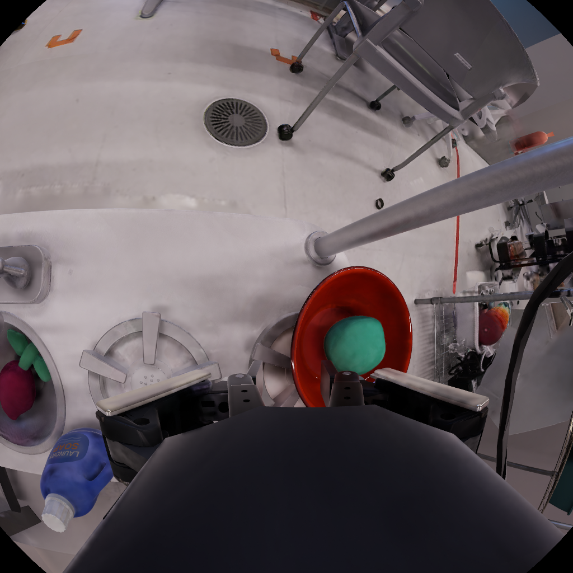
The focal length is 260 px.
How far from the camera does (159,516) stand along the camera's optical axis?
0.042ft

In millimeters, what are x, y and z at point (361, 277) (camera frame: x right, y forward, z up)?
(77, 257, 9)

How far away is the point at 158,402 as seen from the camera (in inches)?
3.22

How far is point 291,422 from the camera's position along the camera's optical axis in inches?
1.14

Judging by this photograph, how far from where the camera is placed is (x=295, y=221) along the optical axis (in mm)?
305

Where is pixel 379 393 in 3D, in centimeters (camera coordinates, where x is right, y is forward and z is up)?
(4.3, 10.6, -4.9)

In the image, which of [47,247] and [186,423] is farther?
[47,247]

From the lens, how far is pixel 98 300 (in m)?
0.20

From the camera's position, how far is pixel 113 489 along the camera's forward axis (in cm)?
47.5

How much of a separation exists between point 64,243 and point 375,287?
1.099 ft

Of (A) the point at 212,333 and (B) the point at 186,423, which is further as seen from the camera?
(A) the point at 212,333

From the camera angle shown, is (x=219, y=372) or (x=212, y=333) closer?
(x=219, y=372)

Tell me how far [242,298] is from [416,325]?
1.01 m

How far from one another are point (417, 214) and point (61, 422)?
38.5 cm

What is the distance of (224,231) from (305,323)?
0.427 ft

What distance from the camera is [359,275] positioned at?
9.93 inches

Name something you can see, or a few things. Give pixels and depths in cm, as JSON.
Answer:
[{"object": "blue detergent bottle", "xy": [76, 475], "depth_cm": 11.0}, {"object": "green plushie", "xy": [352, 346], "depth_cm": 23.0}, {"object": "toy tap knob", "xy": [12, 267], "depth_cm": 12.1}]

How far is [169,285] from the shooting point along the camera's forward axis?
0.24 meters
